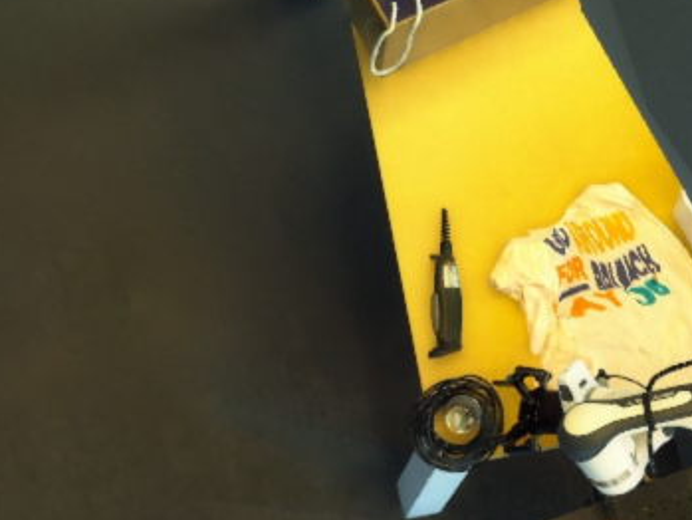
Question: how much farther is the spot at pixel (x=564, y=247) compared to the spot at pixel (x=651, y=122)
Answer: 1.99 meters

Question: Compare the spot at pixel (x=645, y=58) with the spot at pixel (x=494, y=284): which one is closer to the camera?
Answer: the spot at pixel (x=645, y=58)

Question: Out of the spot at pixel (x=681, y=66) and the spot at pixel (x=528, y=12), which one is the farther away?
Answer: the spot at pixel (x=528, y=12)

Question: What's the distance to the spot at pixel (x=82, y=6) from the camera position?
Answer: 5.39 meters

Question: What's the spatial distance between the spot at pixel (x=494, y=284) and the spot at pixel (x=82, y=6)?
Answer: 1.38 meters

